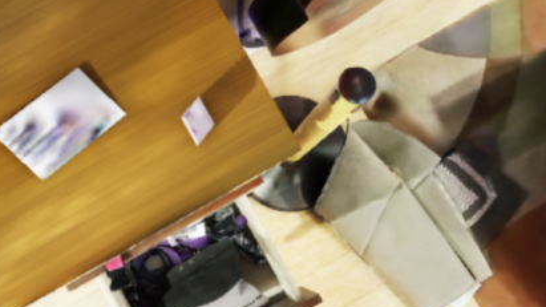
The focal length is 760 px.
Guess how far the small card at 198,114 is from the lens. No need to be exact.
approx. 0.8 metres

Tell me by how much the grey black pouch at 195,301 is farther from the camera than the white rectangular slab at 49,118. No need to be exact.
approx. 0.6 metres

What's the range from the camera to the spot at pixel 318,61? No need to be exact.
approx. 2.4 metres

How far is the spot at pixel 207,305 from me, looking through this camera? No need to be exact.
approx. 1.4 metres

